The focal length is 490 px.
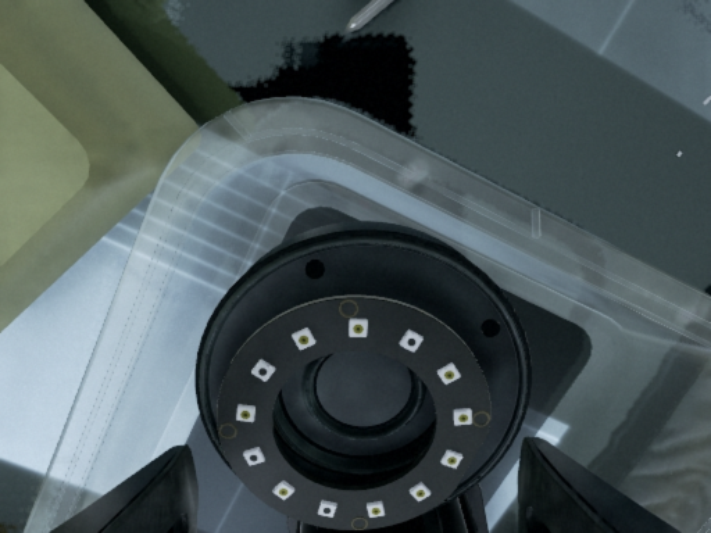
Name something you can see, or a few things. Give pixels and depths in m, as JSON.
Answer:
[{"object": "screwdriver", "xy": [381, 4], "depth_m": 0.098}, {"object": "black round led ring", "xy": [317, 504], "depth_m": 0.109}]

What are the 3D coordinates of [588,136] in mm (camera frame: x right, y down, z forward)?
(54, -30, 114)

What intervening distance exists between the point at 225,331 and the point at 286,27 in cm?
6.6

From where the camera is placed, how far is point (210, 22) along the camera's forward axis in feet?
0.344

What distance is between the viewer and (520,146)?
0.114 meters

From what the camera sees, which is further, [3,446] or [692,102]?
[3,446]

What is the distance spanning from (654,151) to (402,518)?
0.103m

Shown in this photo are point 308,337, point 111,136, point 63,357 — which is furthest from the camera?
point 63,357

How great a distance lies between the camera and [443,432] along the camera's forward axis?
0.104 metres

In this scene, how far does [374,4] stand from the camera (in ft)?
0.321

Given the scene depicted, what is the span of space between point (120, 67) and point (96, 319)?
0.069 metres

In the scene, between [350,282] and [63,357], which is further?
[63,357]

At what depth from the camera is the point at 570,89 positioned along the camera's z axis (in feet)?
0.362

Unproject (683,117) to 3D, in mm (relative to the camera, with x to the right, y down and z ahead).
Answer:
(75, -34, 113)

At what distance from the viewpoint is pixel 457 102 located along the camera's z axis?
111mm

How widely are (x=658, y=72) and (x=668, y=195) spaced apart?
0.029 metres

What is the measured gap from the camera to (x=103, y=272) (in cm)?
12.2

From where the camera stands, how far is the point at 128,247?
12.0 centimetres
